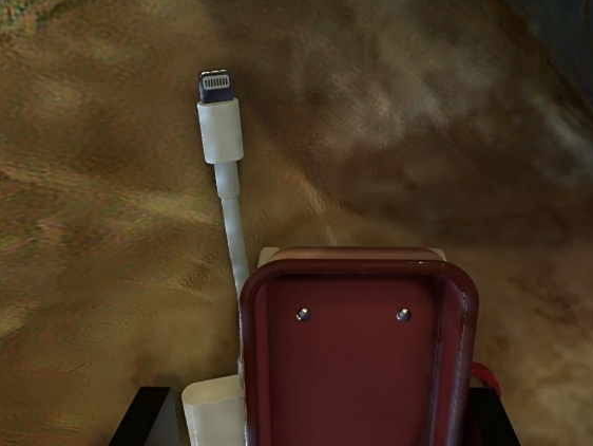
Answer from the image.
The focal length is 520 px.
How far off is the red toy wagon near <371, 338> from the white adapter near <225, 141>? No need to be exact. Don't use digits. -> Two inches
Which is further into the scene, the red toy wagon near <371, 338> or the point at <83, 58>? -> The red toy wagon near <371, 338>
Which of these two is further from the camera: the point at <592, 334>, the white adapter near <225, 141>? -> The point at <592, 334>
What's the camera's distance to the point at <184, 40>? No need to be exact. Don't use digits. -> Four inches
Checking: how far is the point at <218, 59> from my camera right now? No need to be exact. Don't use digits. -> Four inches
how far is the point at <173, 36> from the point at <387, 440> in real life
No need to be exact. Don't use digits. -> Four inches
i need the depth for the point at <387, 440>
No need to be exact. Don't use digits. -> Five inches
